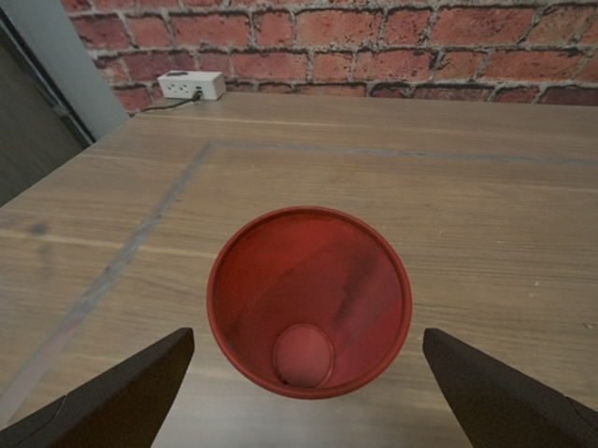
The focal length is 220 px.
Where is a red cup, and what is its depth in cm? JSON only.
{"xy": [264, 306], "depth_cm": 14.8}
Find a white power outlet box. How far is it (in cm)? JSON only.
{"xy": [193, 92], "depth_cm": 54.8}
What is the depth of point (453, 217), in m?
0.291
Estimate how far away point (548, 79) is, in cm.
51.3
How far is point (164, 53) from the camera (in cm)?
56.9
